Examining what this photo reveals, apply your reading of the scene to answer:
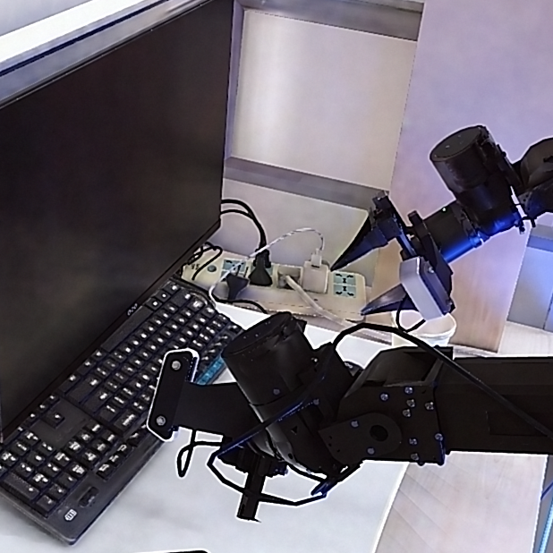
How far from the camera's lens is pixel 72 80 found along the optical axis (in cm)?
90.2

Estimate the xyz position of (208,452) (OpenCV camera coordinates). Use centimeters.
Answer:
(-7.2, 18.9, 106.7)

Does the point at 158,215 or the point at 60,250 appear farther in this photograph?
the point at 158,215

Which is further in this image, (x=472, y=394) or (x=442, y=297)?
(x=442, y=297)

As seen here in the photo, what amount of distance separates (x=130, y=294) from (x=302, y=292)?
13.67 inches

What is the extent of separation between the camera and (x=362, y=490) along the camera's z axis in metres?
1.038

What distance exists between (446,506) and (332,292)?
0.440 meters

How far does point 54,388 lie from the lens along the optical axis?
3.284ft

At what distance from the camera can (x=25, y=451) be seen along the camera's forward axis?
96.1cm

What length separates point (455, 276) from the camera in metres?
1.396

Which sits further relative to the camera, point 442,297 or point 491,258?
point 491,258

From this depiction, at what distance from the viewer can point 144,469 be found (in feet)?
3.376

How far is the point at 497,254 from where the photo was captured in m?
1.367

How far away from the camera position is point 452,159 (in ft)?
3.422

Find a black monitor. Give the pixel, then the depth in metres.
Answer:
(90, 157), 0.967 metres

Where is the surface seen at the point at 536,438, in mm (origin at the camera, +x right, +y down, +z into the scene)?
(162, 101, 626)

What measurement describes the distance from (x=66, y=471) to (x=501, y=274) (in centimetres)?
68.4

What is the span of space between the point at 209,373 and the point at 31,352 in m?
0.279
